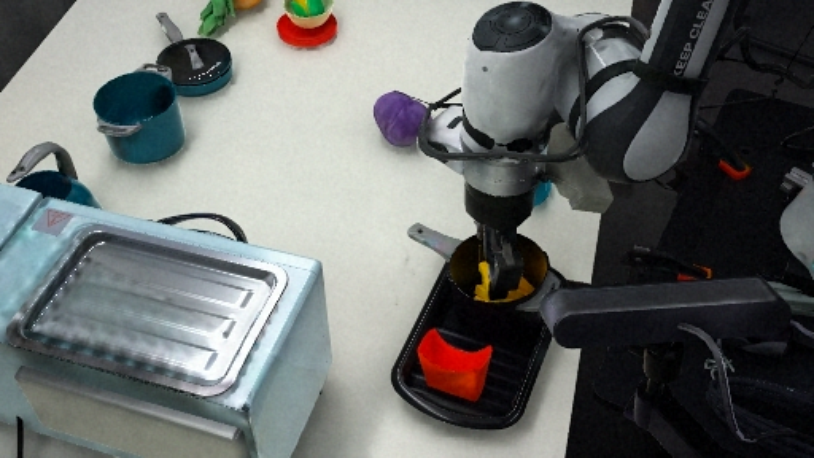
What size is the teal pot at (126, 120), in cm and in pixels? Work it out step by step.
Actual size ≈ 13.5 cm
Edge pixels: (127, 73), (149, 163)
Size in pixels = sqrt((149 - 127)^2 + (163 - 73)^2) = 93 px
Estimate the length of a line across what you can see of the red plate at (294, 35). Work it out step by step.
Actual size ≈ 9.7 cm
Edge pixels: (276, 30), (336, 30)
Size in pixels = 336 - 276 = 60 px
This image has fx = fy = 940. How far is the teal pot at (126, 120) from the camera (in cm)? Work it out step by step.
Depth = focal length * actual size / size in pixels = 940 * 13.5 / 93 = 136.5 cm
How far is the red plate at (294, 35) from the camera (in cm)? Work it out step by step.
Depth = focal length * actual size / size in pixels = 940 * 9.7 / 60 = 152.0 cm
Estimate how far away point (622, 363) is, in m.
1.091
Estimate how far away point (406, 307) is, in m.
1.149
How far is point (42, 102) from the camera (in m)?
1.421
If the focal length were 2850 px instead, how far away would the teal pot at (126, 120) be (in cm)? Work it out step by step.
Depth = focal length * actual size / size in pixels = 2850 * 13.5 / 93 = 413.7 cm
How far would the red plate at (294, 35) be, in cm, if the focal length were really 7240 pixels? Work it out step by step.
Depth = focal length * actual size / size in pixels = 7240 * 9.7 / 60 = 1170.5 cm
